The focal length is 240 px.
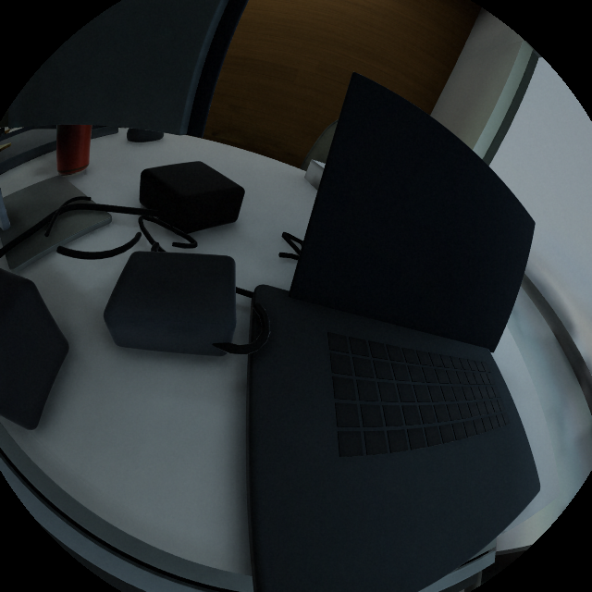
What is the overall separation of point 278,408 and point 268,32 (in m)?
2.43

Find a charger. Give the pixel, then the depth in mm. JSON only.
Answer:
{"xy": [191, 187], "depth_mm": 208}

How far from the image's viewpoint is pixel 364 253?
190mm

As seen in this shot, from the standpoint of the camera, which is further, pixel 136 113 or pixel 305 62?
pixel 305 62

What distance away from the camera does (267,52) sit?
119.4 cm

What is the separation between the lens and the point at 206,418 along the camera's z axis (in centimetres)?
11.6

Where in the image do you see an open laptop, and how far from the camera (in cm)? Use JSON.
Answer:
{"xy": [350, 408], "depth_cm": 13.5}

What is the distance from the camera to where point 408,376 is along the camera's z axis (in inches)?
6.75

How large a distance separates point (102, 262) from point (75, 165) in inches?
10.55

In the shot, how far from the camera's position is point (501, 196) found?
198 mm

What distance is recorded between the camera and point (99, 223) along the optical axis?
0.588 feet

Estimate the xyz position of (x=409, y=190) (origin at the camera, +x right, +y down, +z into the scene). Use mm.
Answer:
(101, -94, 180)

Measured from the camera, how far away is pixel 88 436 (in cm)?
7.6

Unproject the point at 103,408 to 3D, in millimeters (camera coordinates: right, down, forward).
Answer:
(-109, 63, 91)

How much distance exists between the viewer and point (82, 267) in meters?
0.14

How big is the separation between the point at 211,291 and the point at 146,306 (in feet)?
0.13

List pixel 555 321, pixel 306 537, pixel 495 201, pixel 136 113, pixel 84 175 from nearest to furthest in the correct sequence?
pixel 306 537 < pixel 136 113 < pixel 495 201 < pixel 84 175 < pixel 555 321

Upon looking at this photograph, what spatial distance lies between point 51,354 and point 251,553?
0.484 feet

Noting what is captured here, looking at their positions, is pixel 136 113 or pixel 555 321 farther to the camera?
pixel 555 321
